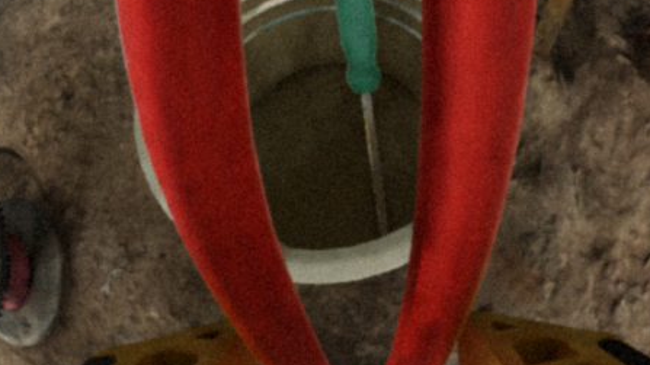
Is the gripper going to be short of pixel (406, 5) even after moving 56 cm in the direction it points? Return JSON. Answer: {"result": false}
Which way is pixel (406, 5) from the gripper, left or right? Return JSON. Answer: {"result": "right"}
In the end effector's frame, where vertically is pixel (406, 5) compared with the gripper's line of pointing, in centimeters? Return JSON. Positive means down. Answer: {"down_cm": -6.9}
